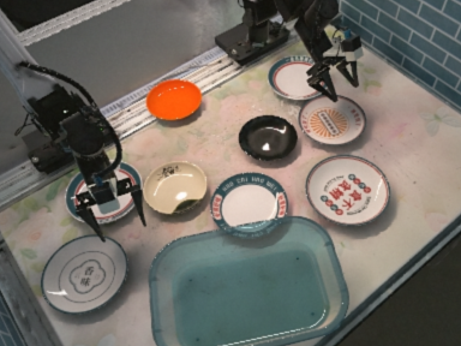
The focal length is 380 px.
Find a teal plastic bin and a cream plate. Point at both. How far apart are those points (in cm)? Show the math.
Teal plastic bin: at (246, 272), depth: about 81.5 cm
Cream plate: at (191, 184), depth: about 92.3 cm
Difference across the image: about 24.8 cm
Depth difference = 92.3 - 81.5 = 10.8 cm
Straight-line distance = sqrt(difference across the image^2 + depth difference^2) = sqrt(24.8^2 + 10.8^2) = 27.0 cm
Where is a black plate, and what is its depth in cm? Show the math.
Location: (252, 141)
Edge pixels: (239, 138), (297, 138)
Span in the image = 297 - 239 = 58 px
Real span: about 15.1 cm
Depth = focal length * real span / span in the image = 380 * 15.1 / 58 = 98.9 cm
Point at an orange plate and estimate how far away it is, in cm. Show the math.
Location: (184, 96)
Edge pixels: (146, 99), (201, 99)
Span in the image = 201 - 146 = 55 px
Real span: about 15.1 cm
Depth = focal length * real span / span in the image = 380 * 15.1 / 55 = 104.3 cm
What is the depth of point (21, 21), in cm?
170.4
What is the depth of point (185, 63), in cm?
113.2
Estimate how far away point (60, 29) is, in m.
1.216
